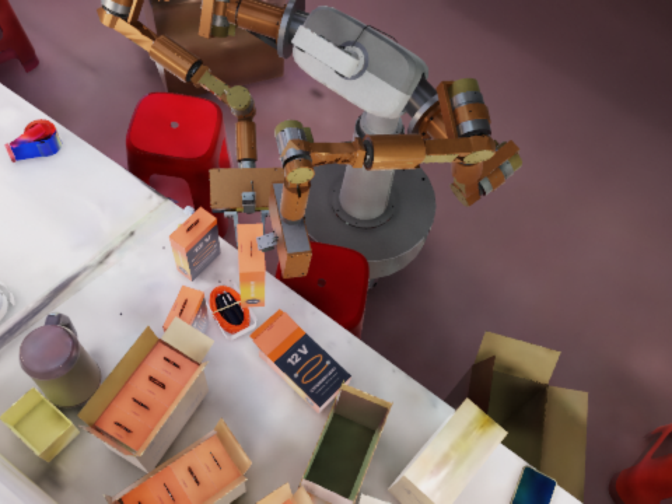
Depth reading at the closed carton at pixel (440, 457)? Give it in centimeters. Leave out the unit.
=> 140
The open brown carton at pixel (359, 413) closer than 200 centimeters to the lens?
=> yep
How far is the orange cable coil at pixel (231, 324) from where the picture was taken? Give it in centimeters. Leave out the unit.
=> 168
